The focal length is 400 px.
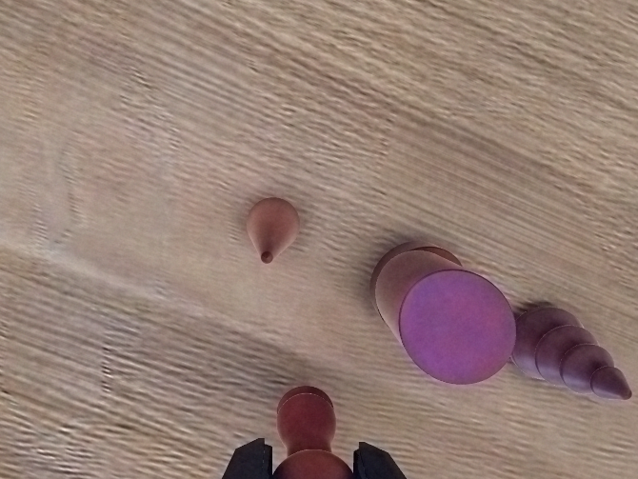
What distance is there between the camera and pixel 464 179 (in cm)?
18.8

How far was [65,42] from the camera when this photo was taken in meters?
0.162

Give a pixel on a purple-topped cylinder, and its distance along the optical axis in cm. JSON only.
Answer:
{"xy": [418, 304], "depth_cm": 13.8}

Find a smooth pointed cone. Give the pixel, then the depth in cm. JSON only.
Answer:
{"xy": [269, 238], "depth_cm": 12.3}

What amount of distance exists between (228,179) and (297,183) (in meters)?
0.031

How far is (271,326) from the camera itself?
7.55 inches

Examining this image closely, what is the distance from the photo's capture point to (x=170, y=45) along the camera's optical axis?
0.167 m

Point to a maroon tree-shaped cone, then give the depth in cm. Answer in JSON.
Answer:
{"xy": [570, 357], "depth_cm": 17.0}

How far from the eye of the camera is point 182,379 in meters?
0.192

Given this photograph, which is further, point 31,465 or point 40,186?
point 31,465

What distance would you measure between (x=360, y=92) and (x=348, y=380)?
0.135 m

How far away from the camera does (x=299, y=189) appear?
0.598ft

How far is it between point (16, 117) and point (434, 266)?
185 millimetres

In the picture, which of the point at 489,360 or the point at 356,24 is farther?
the point at 356,24

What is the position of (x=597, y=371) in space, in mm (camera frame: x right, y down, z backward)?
(104, 50, -161)

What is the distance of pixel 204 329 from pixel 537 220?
16.4cm

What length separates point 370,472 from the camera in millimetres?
126

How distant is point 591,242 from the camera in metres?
0.199

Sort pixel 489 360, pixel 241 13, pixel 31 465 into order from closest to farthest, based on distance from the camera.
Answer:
pixel 489 360
pixel 241 13
pixel 31 465

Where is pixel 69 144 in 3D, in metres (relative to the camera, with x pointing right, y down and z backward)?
(-0.111, -0.042, -0.169)
